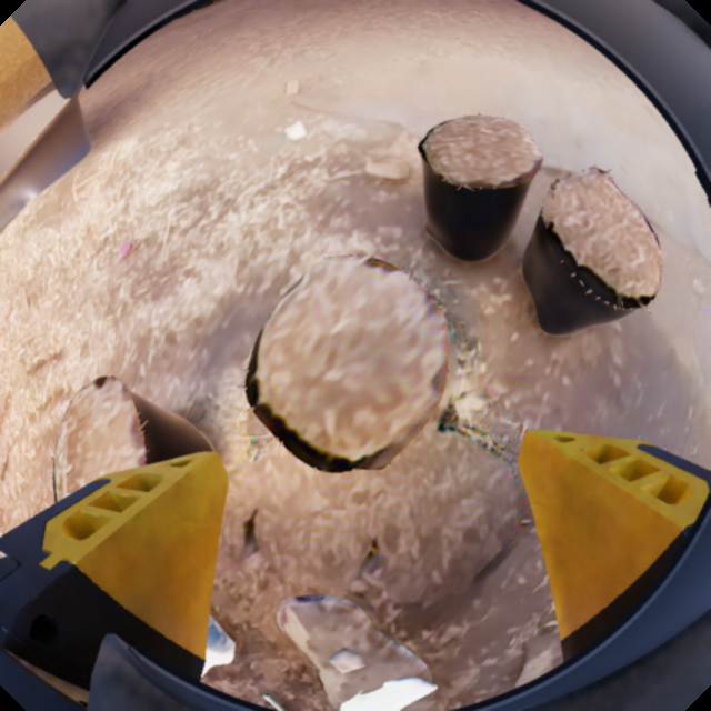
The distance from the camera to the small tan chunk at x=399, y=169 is 314 millimetres.
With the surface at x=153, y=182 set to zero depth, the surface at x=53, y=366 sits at -54 millimetres.
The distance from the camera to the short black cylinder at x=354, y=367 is 143 millimetres.
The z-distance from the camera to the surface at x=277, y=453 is 241 millimetres.
